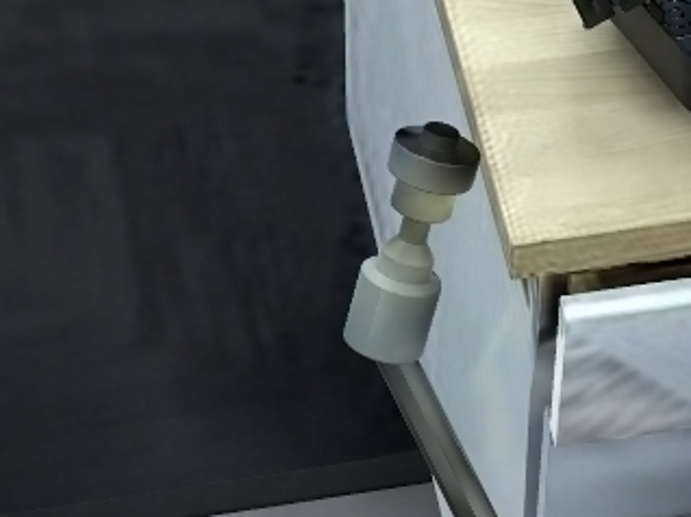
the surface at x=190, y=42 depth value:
10.2 feet
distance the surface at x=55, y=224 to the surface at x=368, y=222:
1.0 feet
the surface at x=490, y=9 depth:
6.4 feet
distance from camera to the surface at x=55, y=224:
9.7 feet
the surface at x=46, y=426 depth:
9.1 feet
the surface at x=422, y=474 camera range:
9.0 feet
